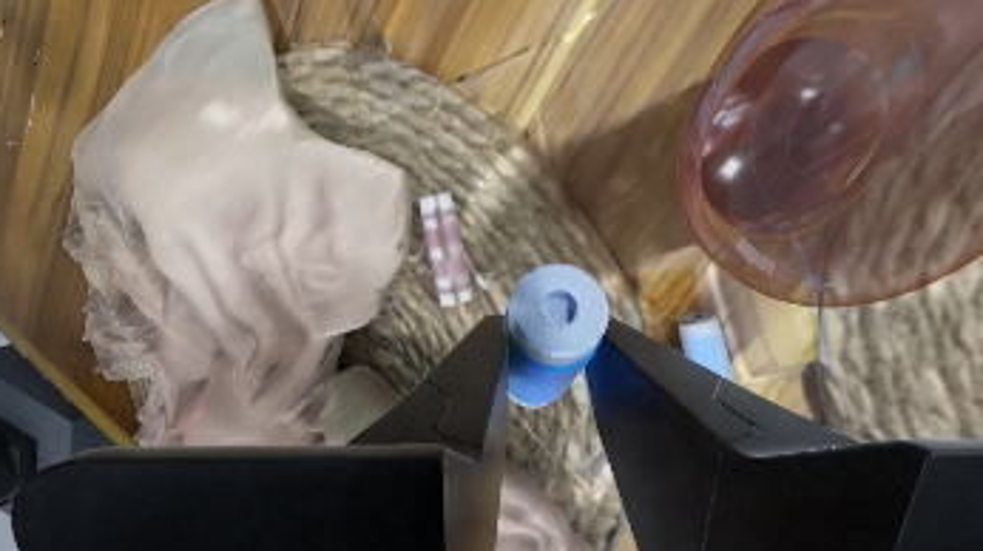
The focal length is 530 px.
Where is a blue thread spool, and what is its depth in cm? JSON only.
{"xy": [555, 313], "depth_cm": 8.9}
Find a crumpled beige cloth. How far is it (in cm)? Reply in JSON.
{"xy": [257, 319], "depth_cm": 26.8}
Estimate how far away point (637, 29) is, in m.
0.226
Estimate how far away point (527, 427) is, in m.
0.271
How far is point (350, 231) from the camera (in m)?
0.253
